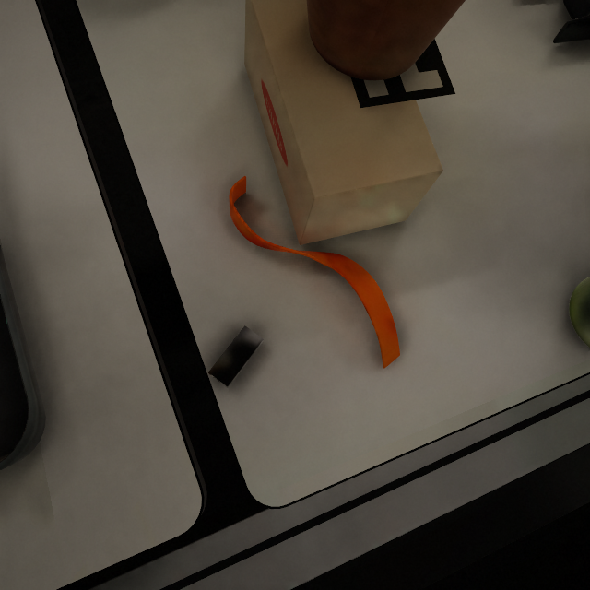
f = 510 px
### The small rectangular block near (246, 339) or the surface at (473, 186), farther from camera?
The surface at (473, 186).

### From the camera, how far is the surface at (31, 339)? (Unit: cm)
26.8 cm.

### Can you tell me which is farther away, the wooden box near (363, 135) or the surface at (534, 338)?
The surface at (534, 338).

